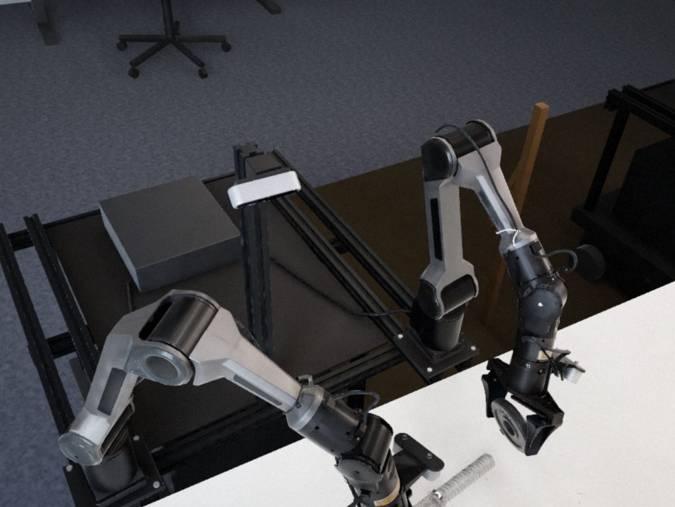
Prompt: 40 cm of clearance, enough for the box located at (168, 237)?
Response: yes

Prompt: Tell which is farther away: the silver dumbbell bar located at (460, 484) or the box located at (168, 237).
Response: the box

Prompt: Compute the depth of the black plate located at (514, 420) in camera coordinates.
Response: 98.4 cm

